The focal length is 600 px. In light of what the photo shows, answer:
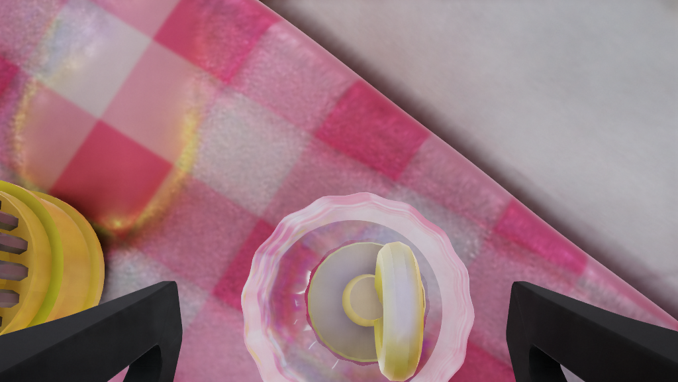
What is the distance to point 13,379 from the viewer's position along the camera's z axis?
0.066 metres

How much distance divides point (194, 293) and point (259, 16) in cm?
9.0

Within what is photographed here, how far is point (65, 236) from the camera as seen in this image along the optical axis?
0.160 m

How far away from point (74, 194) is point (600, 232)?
0.166 metres

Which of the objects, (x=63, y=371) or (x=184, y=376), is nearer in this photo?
(x=63, y=371)

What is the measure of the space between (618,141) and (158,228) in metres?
0.131

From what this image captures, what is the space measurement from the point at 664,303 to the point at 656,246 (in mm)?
41

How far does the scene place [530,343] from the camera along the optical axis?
11.2 centimetres

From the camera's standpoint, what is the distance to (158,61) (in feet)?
0.630

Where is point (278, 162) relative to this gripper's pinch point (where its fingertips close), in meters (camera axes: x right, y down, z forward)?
(-0.020, -0.034, 0.059)

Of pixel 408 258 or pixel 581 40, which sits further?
pixel 581 40

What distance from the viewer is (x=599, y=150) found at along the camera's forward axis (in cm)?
15.0

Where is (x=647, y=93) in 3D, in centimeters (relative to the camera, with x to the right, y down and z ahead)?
(6.2, -1.9, 12.0)

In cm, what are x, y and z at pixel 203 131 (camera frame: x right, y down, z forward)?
(-4.3, -1.9, 18.8)

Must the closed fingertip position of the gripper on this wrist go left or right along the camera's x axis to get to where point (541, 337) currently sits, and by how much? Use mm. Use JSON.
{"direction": "right", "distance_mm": 35}

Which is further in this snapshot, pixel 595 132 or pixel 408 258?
pixel 595 132

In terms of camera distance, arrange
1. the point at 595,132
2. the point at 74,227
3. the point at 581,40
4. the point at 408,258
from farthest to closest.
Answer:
the point at 74,227, the point at 595,132, the point at 581,40, the point at 408,258

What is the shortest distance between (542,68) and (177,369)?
13.1 cm

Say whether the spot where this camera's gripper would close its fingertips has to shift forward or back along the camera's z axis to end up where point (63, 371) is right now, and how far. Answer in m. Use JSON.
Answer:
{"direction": "back", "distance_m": 0.050}

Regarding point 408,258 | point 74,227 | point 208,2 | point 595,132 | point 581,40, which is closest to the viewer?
point 408,258

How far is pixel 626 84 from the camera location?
0.122m

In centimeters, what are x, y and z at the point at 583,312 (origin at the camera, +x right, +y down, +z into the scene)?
(3.8, 1.9, 9.4)

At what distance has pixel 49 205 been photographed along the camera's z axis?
170 millimetres

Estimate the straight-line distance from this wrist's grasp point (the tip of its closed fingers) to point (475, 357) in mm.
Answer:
66

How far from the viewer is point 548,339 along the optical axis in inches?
4.06

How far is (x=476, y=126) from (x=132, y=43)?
114 millimetres

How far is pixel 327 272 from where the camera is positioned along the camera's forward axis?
9.4 centimetres
